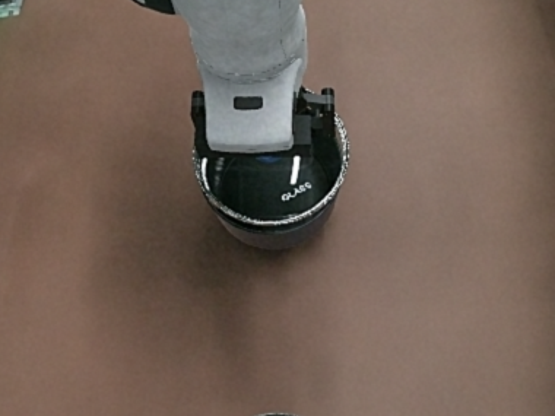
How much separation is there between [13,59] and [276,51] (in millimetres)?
650

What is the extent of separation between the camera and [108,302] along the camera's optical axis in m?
0.724

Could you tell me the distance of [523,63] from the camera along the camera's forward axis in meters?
0.807

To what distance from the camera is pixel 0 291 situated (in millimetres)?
737

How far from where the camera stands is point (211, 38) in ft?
1.232

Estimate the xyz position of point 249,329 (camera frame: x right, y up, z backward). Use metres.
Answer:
(-0.033, -0.148, -0.705)

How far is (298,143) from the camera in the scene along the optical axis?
442mm

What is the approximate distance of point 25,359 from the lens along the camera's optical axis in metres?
0.703

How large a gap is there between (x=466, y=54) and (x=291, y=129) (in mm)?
509

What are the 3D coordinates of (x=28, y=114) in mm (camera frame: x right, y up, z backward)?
(-378, 147, -829)

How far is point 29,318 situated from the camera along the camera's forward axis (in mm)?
722

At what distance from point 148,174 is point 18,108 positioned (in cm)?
25.5

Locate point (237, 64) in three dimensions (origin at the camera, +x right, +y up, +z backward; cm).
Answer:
(-2.7, 10.1, -40.2)

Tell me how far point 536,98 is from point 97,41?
67.3 cm

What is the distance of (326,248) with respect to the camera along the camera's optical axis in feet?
2.405

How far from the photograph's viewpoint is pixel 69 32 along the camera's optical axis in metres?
0.876

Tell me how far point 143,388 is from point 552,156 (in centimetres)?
62.9

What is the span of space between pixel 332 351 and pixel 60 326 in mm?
353
